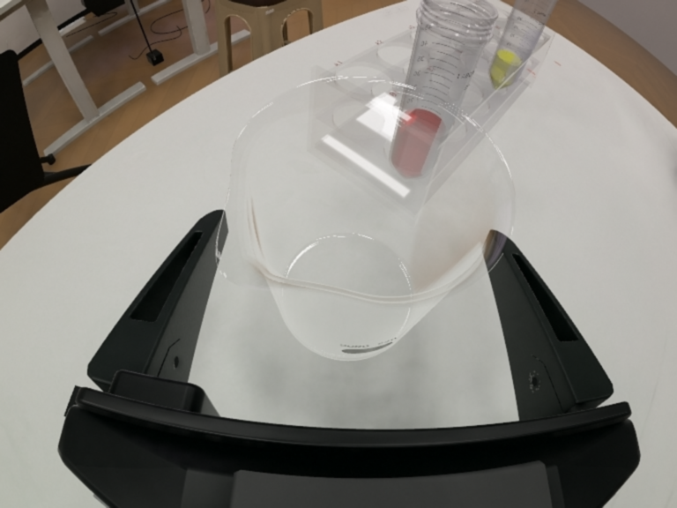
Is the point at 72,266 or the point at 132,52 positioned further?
the point at 132,52

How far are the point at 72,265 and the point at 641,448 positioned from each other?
380 mm

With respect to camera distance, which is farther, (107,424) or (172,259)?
(172,259)

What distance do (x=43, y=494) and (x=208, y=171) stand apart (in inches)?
8.88

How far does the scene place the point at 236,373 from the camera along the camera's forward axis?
155 millimetres

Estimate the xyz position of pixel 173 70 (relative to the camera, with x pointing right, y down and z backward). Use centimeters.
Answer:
(-72.8, -81.0, -126.7)

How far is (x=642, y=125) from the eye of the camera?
286 millimetres

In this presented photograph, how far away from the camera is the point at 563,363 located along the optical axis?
7.1 centimetres

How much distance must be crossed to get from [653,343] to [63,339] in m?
0.382

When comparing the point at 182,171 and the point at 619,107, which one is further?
the point at 619,107

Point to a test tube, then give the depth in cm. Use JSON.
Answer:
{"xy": [523, 13], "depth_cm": 18.1}

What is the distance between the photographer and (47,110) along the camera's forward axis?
1.203 metres

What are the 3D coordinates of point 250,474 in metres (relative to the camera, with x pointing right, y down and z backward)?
(-0.010, 0.026, -0.035)

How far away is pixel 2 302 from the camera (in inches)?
6.14

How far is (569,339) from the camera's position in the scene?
3.21 inches

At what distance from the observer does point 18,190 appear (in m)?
0.508

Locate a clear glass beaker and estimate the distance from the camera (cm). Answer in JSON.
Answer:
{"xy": [398, 187], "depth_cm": 14.3}

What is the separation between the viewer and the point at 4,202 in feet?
1.565

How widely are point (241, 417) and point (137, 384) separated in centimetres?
10.3
